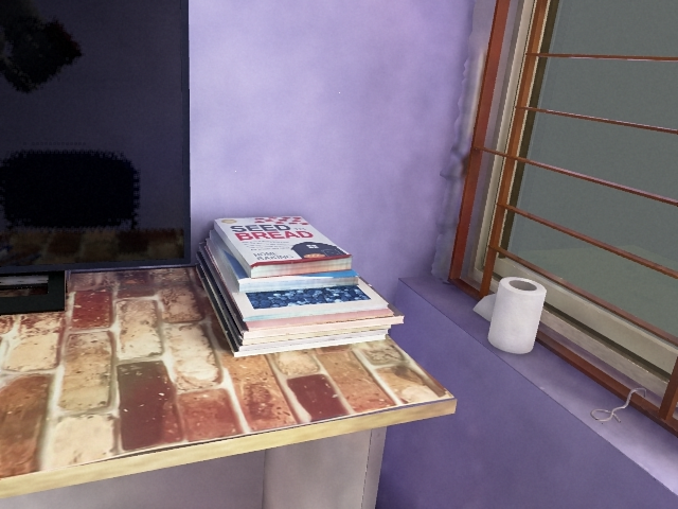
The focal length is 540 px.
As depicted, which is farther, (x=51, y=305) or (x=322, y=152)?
(x=322, y=152)

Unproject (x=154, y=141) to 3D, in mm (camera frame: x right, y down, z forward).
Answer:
(-251, -153, 727)

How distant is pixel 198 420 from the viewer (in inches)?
20.84

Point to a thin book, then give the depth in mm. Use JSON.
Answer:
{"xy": [313, 339], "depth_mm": 675}

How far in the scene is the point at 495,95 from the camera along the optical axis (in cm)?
99.9

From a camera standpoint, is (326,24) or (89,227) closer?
(89,227)

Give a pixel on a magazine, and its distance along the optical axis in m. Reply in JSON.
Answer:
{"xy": [283, 299], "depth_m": 0.690}

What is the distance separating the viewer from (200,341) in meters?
0.672

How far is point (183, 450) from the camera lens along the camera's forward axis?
1.614ft

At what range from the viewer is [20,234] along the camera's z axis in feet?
2.313

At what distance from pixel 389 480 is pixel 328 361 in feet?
2.114

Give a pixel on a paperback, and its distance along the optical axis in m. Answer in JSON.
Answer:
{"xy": [308, 248], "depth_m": 0.782}

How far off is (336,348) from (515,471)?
0.354 m

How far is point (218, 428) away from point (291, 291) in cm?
23.7

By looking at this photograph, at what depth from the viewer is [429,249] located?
1096 mm

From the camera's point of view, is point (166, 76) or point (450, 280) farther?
point (450, 280)

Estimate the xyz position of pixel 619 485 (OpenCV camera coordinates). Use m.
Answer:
(0.333, 0.274, 0.636)

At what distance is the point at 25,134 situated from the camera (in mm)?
670

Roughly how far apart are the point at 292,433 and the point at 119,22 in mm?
536

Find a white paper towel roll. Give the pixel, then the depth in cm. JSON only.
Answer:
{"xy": [514, 331], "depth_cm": 82.0}

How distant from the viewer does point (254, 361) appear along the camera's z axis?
64.2 cm
